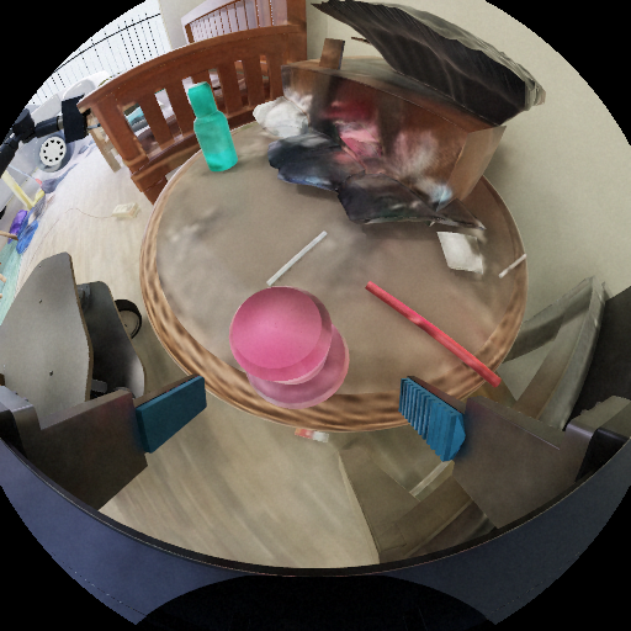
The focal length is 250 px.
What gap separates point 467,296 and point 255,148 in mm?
344

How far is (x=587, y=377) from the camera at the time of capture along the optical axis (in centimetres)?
12.7

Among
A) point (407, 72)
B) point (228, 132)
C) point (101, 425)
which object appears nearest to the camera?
point (101, 425)

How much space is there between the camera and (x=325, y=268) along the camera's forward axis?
0.721ft

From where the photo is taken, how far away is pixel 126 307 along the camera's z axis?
0.572 metres

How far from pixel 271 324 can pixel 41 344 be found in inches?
21.03

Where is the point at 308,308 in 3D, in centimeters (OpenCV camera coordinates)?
(-0.2, -0.2, 6.2)

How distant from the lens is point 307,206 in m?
0.250

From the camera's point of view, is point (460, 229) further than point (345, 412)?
Yes

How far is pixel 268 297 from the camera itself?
64 mm

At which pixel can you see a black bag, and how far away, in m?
(409, 56), 0.138 m

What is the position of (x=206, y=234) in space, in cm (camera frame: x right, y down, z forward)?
(-11.8, -8.7, 23.9)

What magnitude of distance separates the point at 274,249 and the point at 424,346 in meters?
0.163

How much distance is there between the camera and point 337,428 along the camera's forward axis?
17.5 centimetres

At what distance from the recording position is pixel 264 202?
25.4 cm

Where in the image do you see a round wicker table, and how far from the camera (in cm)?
(236, 385), 18.0 cm

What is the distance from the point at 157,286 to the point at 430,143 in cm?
29.1

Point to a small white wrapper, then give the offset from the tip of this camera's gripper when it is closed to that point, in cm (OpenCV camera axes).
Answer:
(466,247), offset (15.4, -10.3, 9.7)

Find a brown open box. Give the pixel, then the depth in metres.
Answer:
(412, 131), 0.163 metres

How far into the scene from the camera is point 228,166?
28.0cm

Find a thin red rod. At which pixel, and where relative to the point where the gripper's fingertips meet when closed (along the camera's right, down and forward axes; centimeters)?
(467, 358), offset (13.4, -0.1, 7.1)

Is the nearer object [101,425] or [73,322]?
[101,425]
